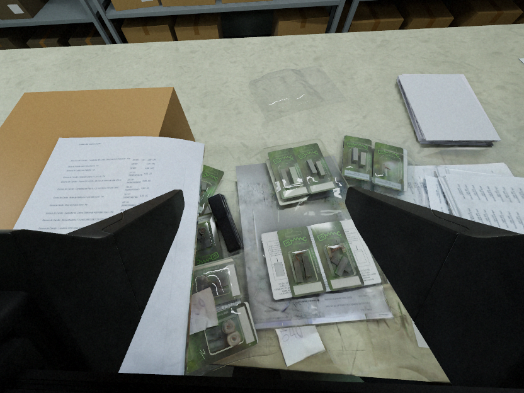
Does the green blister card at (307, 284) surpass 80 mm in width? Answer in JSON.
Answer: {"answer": false}
